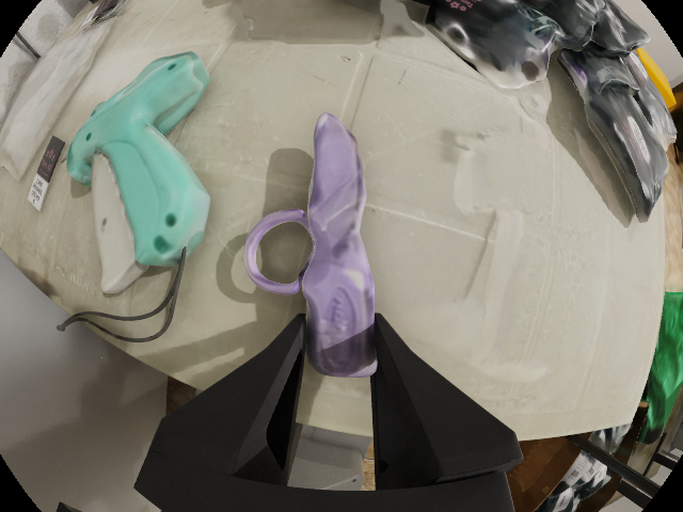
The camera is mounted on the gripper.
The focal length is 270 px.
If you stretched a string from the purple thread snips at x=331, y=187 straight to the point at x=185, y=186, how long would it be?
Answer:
The distance is about 67 mm.
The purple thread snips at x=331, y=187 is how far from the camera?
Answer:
It's roughly 105 mm from the lens.
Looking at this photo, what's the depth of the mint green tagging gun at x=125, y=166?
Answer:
It's about 104 mm away.
